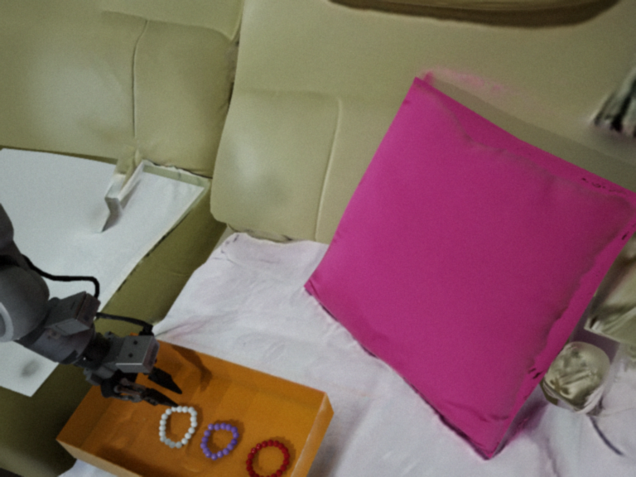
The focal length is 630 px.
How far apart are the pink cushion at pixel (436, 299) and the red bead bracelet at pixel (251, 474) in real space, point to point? 362 mm
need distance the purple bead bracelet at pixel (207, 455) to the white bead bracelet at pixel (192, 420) 67 mm
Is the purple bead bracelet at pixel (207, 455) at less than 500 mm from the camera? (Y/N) N
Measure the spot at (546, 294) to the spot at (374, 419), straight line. 309 mm
